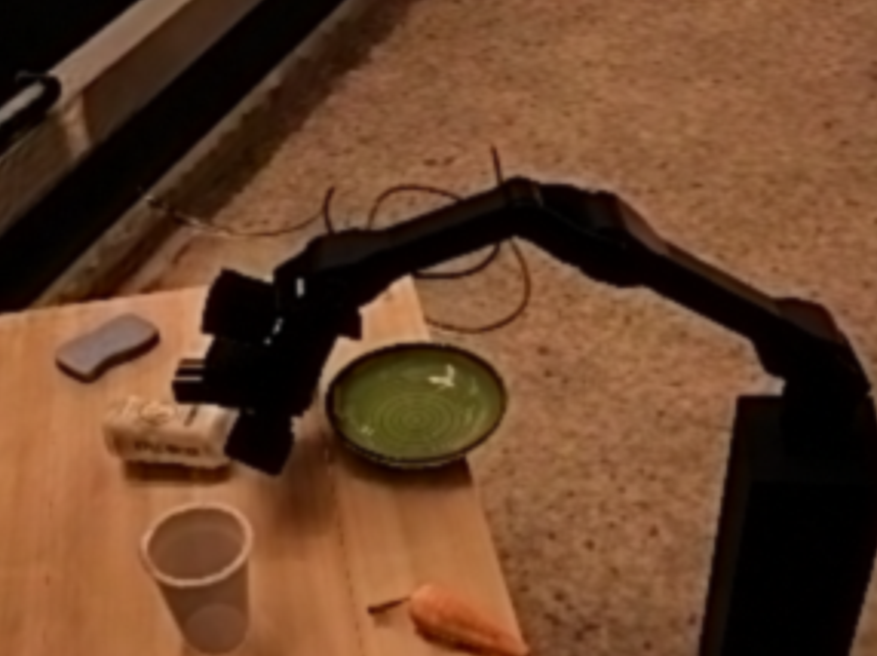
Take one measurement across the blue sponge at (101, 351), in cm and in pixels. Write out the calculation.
Physical span ≈ 12.6 cm
Edges: (63, 370), (154, 325)
Apparent span = √((154 - 63)² + (370 - 325)²) = 102 px
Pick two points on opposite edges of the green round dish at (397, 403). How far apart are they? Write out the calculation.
Physical span ≈ 19.6 cm
Edges: (325, 403), (505, 403)
Apparent span = 505 - 325 = 180 px
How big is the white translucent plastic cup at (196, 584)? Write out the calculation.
Physical span ≈ 14.2 cm
Edges: (196, 502), (196, 652)
Apparent span = 652 - 502 = 150 px
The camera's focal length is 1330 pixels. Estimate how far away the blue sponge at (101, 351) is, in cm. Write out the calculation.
Depth = focal length × physical span / apparent span = 1330 × 12.6 / 102 = 164.3 cm
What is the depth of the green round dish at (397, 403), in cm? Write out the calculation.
Depth = focal length × physical span / apparent span = 1330 × 19.6 / 180 = 144.8 cm
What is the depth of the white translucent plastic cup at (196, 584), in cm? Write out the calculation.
Depth = focal length × physical span / apparent span = 1330 × 14.2 / 150 = 125.9 cm
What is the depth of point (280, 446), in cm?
130.2
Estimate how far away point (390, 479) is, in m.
1.414
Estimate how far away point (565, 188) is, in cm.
123.5
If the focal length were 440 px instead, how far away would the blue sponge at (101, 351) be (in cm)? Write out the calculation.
Depth = focal length × physical span / apparent span = 440 × 12.6 / 102 = 54.4 cm
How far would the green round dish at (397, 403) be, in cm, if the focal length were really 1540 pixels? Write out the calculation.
Depth = focal length × physical span / apparent span = 1540 × 19.6 / 180 = 167.7 cm
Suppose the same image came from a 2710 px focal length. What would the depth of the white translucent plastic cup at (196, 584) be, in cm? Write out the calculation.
Depth = focal length × physical span / apparent span = 2710 × 14.2 / 150 = 256.5 cm
